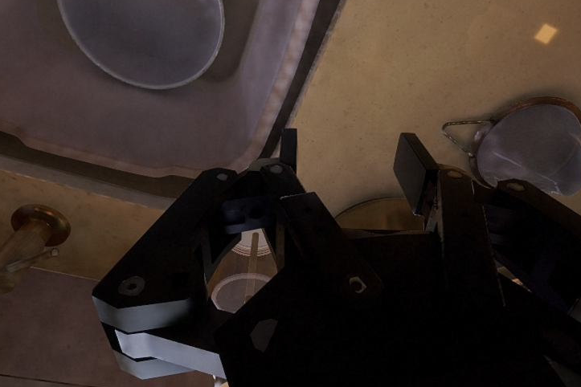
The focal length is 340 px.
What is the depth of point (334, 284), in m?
0.072
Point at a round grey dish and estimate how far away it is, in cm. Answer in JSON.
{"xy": [158, 14], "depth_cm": 38.1}
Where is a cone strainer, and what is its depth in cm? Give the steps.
Pixel: (550, 151)
Opposite edges: (552, 96), (570, 195)
Apparent size = √((570 - 552)² + (195 - 96)²) = 101 px
Actual size ≈ 8.4 cm
Depth = focal length · actual size / apparent size = 340 · 8.4 / 101 = 28.3 cm
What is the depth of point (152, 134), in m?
0.370
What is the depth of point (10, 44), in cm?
36.4
